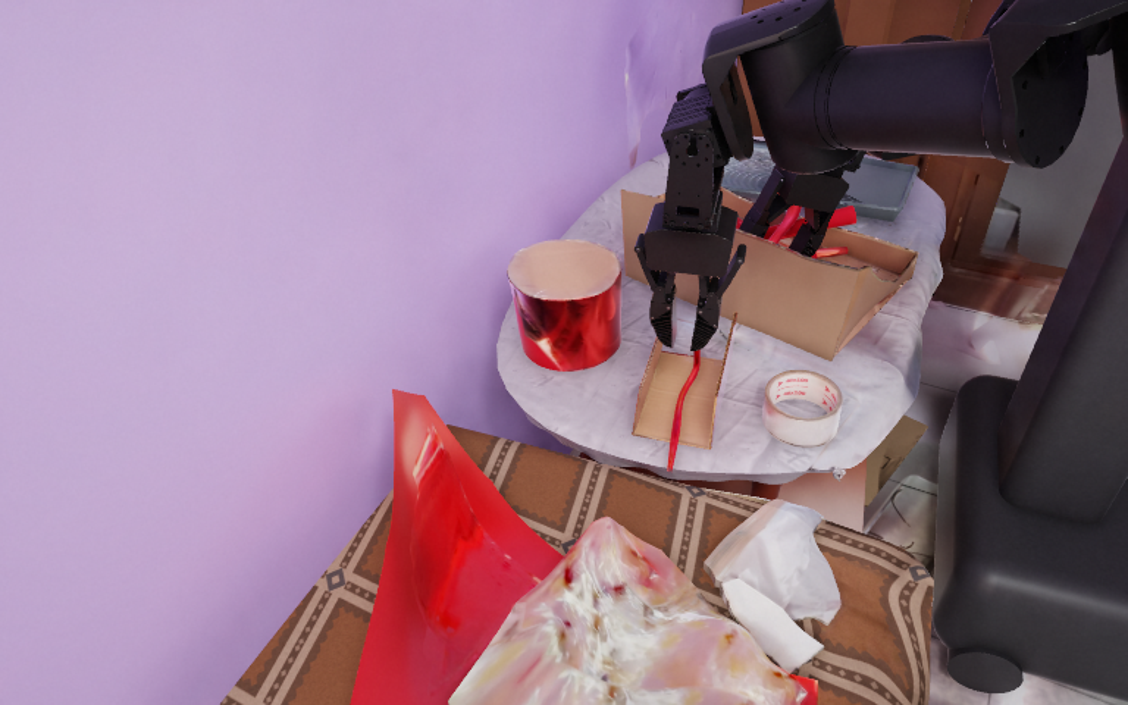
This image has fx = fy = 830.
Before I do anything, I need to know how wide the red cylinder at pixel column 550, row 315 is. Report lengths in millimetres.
135 millimetres
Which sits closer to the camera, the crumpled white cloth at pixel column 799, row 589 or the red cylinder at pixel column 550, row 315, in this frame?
the crumpled white cloth
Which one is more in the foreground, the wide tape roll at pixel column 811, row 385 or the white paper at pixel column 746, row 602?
the white paper
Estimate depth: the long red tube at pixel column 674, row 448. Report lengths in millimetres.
923 millimetres
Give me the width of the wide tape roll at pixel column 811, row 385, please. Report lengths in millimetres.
82 millimetres
